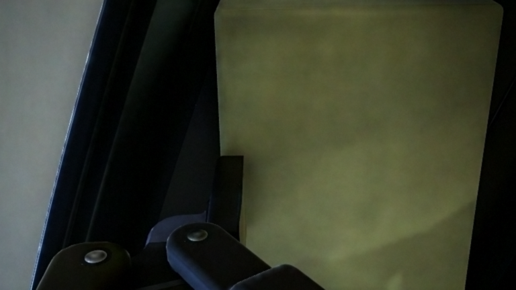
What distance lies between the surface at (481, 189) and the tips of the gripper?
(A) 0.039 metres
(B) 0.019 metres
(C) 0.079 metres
A
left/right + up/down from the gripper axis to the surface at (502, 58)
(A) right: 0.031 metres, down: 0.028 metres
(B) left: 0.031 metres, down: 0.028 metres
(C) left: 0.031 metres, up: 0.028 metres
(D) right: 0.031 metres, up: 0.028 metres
D
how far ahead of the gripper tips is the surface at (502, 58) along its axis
0.012 metres
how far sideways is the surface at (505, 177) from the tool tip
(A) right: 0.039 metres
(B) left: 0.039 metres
A
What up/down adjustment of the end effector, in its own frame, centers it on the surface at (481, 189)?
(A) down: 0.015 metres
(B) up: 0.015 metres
A
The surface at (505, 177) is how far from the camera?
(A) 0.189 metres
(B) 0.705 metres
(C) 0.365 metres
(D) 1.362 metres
A
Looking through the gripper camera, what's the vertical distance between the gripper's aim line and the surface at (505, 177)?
Down: 0.011 metres
